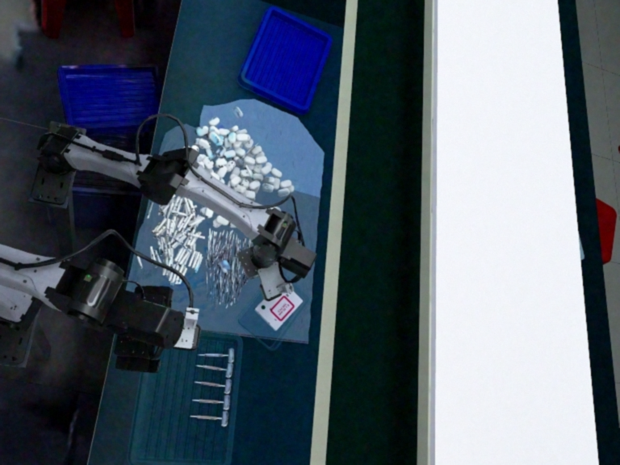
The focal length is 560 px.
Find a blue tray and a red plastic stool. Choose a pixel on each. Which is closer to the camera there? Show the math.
Blue tray: pixel (270, 74), depth ~ 160.1 cm
Red plastic stool: pixel (54, 8), depth ~ 206.7 cm
Depths: 160.1 < 206.7
Closer: blue tray
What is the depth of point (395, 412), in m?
1.437
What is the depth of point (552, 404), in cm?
107.4
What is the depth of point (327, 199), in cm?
155.0
